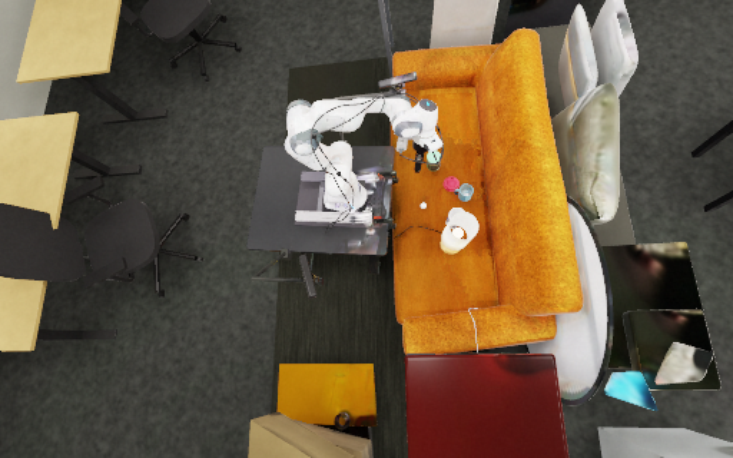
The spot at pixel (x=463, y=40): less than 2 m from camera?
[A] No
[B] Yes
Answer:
[A] No
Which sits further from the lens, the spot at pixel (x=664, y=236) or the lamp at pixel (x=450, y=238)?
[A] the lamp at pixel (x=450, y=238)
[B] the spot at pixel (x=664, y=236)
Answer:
[B] the spot at pixel (x=664, y=236)
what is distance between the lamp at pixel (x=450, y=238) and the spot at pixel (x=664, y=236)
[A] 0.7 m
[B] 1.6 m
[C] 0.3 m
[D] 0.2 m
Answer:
[B] 1.6 m
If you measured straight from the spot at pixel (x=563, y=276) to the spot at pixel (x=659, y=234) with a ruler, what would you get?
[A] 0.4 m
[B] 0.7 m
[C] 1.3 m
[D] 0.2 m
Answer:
[C] 1.3 m
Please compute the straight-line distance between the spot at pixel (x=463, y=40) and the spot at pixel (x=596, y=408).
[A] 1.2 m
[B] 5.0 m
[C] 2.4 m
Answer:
[C] 2.4 m
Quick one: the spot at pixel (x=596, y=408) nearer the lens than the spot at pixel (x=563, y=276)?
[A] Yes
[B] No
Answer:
[B] No
